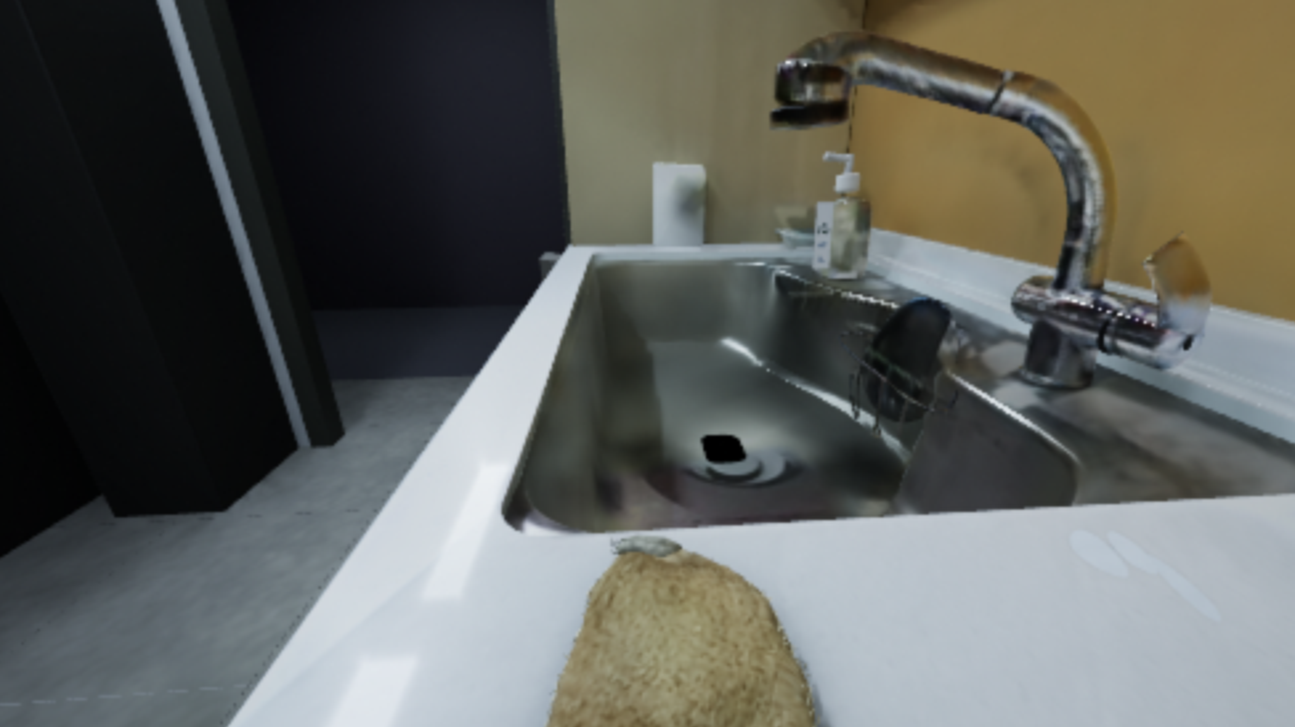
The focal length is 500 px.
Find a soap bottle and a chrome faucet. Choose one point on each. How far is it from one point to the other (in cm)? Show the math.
Soap bottle: pixel (853, 213), depth ≈ 80.5 cm
Chrome faucet: pixel (1054, 301), depth ≈ 41.4 cm
Offset across the image ≈ 19.5 cm
Depth offset = 80.5 − 41.4 = 39.1 cm
Straight-line distance = √(offset across the image² + depth offset²) = √(19.5² + 39.1²) = 43.7 cm
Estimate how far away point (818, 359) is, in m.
0.85
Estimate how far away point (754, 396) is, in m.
0.88
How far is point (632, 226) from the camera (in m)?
1.10
